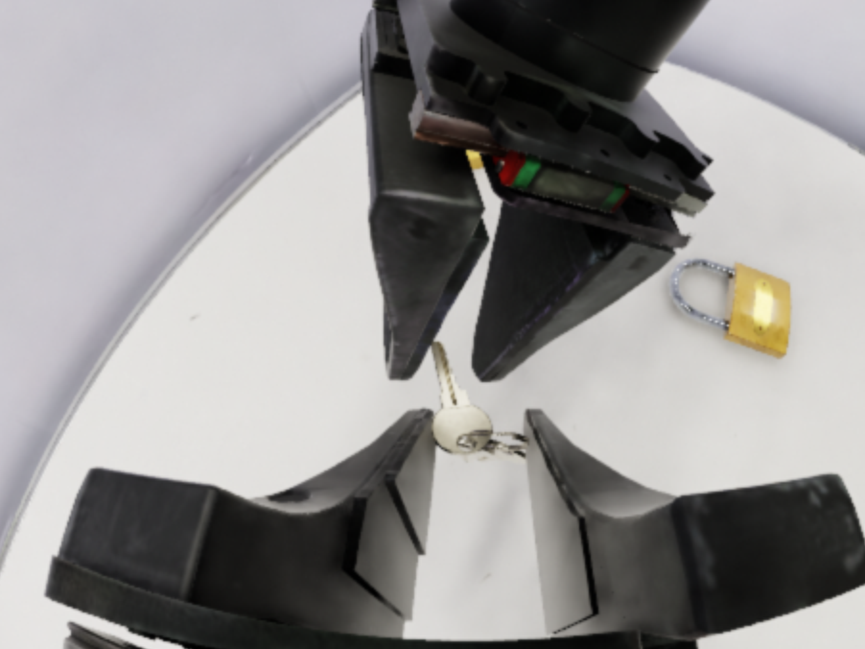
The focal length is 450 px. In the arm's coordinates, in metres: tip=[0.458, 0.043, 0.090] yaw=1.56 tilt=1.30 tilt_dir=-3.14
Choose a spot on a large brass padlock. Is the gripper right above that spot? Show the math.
Large brass padlock: at (770, 329)
Going straight down, the gripper lands at: (499, 475)
Gap right in the image ≈ 0.202 m
Gap up in the image ≈ 0.084 m
Image right, in the arm's axes = (cos(yaw), sin(yaw)) = (cos(1.56), sin(1.56)) = (0.011, 1.000)
Image up, in the arm's axes = (-sin(yaw), cos(yaw)) = (-1.000, 0.011)
Move = gap right × image right + gap up × image up = 0.202 × (0.011, 1.000) + 0.084 × (-1.000, 0.011) = (-0.082, 0.203) m
Goal = tip + move = (0.458, 0.043) + (-0.082, 0.203) = (0.376, 0.246) m
Length of the move = √((-0.082)² + 0.203²) = 0.219 m
Lined up (within 0.02 m)? 0.219 ≥ 0.02, so no
